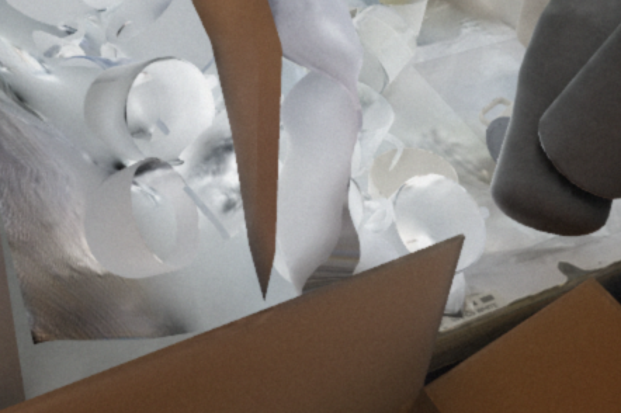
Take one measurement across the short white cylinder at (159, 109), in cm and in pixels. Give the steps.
Physical span ≈ 11.2 cm
Edge pixels: (83, 98), (214, 117)
Span in pixels = √((214 - 83)² + (117 - 98)²) = 132 px
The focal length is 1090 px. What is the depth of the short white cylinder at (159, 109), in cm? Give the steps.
Distance = focal length · physical span / span in pixels = 1090 · 11.2 / 132 = 92.5 cm
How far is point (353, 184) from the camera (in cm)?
89.7
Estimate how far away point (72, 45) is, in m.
1.009
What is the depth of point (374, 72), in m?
1.332
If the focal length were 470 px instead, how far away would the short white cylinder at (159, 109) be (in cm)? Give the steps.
Distance = focal length · physical span / span in pixels = 470 · 11.2 / 132 = 39.9 cm
